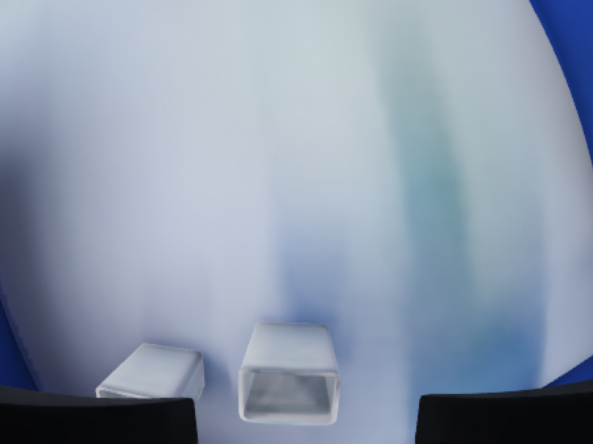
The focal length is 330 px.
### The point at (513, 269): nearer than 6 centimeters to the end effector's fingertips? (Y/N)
N

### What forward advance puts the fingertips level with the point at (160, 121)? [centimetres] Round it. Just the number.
6

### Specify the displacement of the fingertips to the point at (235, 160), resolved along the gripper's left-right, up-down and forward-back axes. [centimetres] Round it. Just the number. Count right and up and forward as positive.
(-3, 8, 7)

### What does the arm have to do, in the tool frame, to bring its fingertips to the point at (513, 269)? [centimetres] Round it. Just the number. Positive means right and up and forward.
(11, 3, 7)

